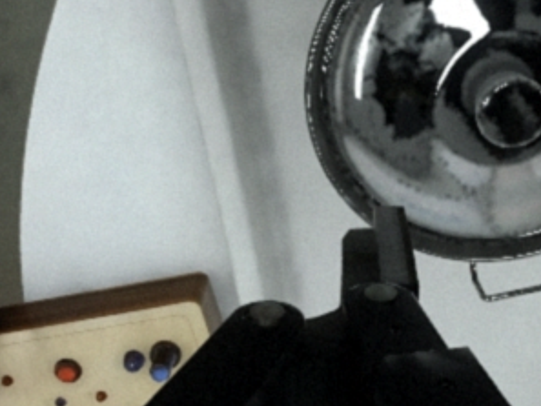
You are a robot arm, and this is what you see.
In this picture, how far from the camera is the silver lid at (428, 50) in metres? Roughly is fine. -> The depth is 0.18 meters.
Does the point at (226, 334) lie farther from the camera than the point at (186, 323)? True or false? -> False.
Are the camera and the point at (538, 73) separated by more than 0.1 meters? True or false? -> True.
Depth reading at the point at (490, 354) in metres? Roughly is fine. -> Somewhere near 0.39 meters.
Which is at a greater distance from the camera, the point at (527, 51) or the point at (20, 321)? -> The point at (20, 321) is the more distant one.
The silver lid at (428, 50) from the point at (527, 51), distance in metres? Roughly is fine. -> Close to 0.02 meters.
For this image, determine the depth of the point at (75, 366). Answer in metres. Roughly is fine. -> 0.38 meters, roughly.
